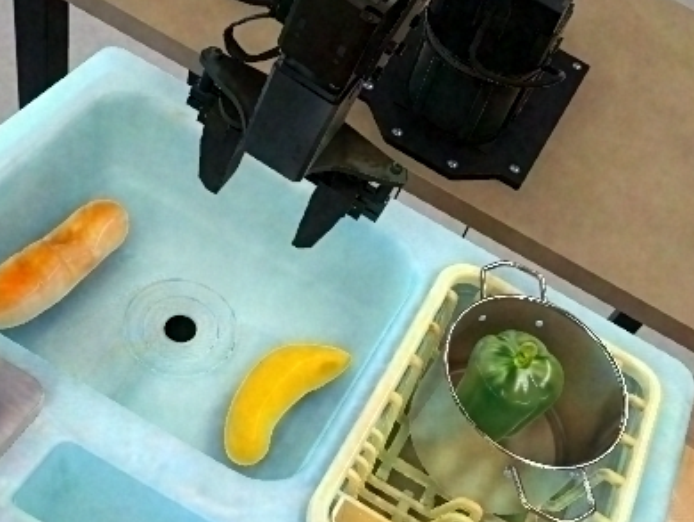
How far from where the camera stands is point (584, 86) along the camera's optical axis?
0.794 m

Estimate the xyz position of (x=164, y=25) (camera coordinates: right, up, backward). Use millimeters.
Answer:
(-143, 185, -693)

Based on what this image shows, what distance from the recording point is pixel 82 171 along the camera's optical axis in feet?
1.640

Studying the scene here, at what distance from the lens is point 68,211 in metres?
0.500

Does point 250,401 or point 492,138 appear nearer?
point 250,401

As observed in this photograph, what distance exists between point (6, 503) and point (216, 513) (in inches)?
3.18

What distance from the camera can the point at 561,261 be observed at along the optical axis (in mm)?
655

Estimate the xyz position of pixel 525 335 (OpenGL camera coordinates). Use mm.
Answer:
(91, -38, -437)

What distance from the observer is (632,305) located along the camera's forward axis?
2.140ft

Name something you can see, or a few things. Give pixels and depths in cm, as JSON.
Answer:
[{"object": "elongated lumpy food", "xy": [77, 253], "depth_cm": 45.3}, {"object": "yellow banana", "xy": [248, 442], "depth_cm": 41.8}, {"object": "green bell pepper", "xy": [493, 385], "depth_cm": 41.5}, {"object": "silver metal pot", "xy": [536, 467], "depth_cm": 38.8}]

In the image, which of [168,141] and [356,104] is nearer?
[168,141]

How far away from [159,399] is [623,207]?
43.1cm

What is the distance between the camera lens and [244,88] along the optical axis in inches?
14.46

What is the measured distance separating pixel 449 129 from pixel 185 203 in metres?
0.247

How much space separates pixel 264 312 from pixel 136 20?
317mm

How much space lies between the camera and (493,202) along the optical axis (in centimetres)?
66.8

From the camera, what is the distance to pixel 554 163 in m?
0.716

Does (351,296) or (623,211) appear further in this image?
(623,211)
